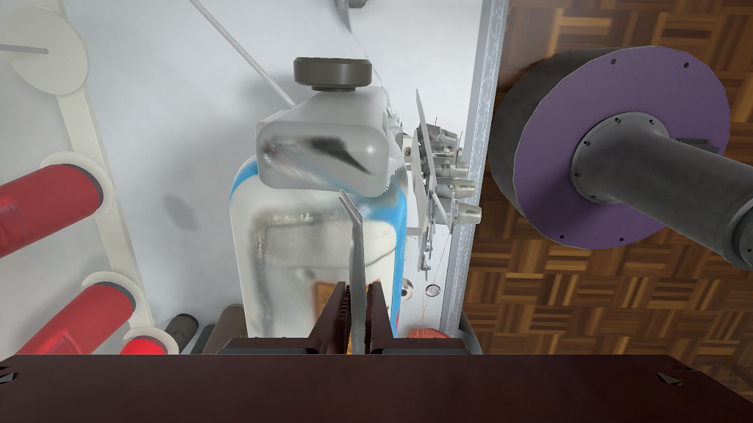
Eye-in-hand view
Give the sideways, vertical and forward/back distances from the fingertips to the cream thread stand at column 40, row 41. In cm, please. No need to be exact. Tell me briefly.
About 29 centimetres left, 18 centimetres up and 16 centimetres forward.
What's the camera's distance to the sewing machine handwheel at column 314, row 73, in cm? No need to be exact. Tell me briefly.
Looks like 31 centimetres.
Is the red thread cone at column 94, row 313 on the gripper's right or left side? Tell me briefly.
Going by the photo, left.
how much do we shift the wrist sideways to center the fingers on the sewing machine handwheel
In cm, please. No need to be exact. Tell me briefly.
Roughly 5 centimetres left for the sewing machine handwheel.
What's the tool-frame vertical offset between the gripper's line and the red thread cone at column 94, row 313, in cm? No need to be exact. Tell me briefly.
Around 8 centimetres down, I think.
